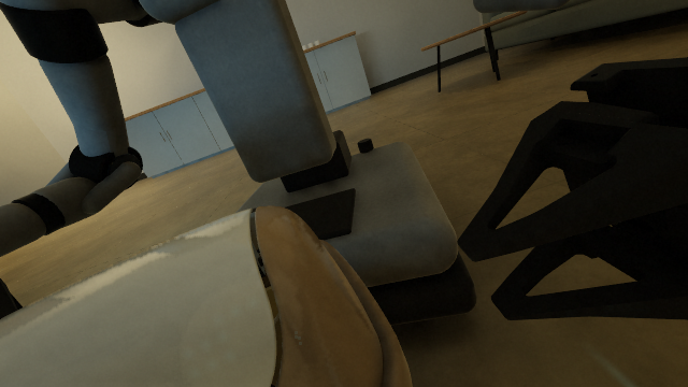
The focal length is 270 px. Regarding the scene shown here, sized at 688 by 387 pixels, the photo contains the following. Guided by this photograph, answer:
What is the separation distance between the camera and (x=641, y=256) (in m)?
0.12

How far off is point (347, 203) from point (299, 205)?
11.4cm

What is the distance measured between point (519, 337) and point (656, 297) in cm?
32.0

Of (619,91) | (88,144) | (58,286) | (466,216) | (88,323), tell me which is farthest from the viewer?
(58,286)

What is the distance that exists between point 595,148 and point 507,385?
34.2 centimetres

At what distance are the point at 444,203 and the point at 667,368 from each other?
47.3 centimetres

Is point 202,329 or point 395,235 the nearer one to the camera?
point 202,329

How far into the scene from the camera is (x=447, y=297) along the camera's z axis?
35.4 cm

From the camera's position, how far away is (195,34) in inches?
15.72

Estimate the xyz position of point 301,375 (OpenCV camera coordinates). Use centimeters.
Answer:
(-1.5, 6.5, 9.4)

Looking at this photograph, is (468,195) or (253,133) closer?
(253,133)

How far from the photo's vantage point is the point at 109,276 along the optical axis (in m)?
0.10

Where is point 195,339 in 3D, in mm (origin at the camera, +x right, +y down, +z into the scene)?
(-47, 46, 84)

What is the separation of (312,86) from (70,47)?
0.33m

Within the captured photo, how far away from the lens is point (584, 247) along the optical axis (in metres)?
0.15

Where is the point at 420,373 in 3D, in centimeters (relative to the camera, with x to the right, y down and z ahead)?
(10.6, 24.8, 36.5)

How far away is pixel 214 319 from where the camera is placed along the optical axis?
0.284 feet

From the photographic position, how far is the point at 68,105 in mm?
402

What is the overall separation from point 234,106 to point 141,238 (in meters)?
1.37

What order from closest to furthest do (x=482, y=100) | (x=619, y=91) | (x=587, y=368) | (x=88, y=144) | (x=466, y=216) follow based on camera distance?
(x=619, y=91) < (x=587, y=368) < (x=88, y=144) < (x=466, y=216) < (x=482, y=100)

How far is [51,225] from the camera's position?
0.40 metres

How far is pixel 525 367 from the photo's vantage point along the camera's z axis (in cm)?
33.1
